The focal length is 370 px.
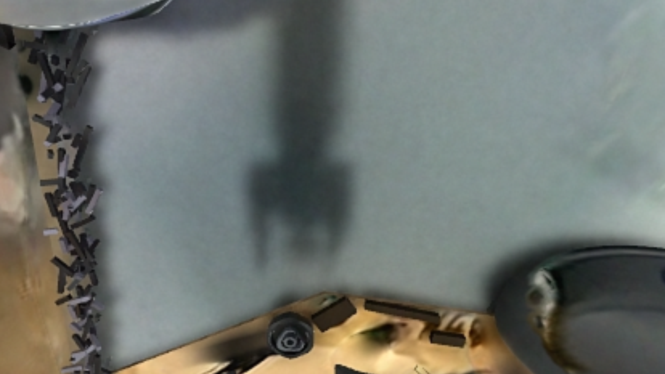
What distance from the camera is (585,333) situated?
8.67 inches

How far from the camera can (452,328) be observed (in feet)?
0.838

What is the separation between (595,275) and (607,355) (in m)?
0.039

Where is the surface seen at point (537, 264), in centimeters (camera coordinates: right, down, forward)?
(11.4, 4.2, 23.9)

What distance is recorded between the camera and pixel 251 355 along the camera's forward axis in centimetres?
25.2

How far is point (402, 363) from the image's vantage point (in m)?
0.263

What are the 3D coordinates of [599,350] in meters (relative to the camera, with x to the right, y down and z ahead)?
(0.132, 0.082, 0.220)

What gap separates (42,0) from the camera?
0.288 feet

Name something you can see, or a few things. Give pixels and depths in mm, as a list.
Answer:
- dial (297, 334): 233 mm

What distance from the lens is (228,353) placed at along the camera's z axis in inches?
9.86

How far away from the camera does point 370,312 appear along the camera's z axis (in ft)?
0.808

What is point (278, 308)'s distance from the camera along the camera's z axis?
243mm
